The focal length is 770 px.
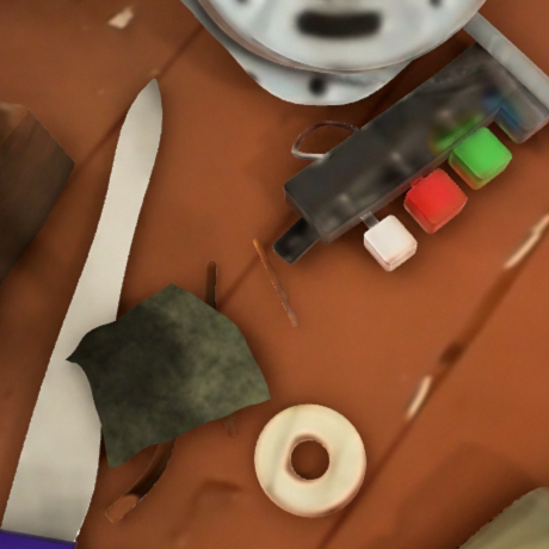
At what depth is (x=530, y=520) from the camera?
18.2 cm

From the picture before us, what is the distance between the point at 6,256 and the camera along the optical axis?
0.728 ft

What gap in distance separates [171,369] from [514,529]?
0.098m

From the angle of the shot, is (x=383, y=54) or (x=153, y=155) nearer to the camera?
(x=383, y=54)

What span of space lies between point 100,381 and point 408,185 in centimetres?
10.2

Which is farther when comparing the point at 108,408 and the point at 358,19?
the point at 108,408

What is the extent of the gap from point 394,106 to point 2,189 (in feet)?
0.356

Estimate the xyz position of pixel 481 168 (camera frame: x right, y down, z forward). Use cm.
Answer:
(5.8, -2.9, 21.4)

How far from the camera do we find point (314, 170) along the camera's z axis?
8.35 inches

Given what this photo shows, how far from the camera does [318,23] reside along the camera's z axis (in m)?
0.185

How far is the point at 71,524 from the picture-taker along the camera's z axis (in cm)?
20.4

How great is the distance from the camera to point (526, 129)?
0.706ft

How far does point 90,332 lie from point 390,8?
0.116 m

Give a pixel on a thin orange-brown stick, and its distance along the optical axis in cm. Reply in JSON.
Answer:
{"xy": [278, 289], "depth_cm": 21.9}

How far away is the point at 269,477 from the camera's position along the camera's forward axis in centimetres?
20.5

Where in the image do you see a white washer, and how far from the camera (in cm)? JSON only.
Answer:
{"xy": [272, 450], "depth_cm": 20.7}

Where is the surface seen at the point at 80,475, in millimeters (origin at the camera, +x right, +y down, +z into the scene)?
(-53, 55, 207)

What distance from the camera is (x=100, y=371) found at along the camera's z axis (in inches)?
8.21

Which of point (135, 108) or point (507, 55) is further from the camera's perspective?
point (135, 108)
